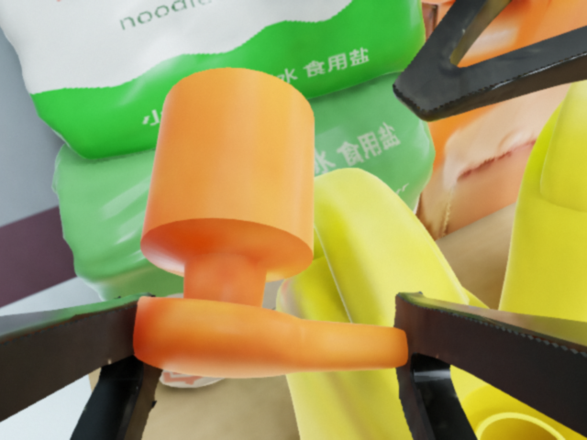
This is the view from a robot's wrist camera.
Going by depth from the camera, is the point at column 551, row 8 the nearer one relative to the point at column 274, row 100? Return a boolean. false
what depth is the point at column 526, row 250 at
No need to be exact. 30 centimeters
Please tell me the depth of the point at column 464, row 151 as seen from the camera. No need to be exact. 45 centimeters
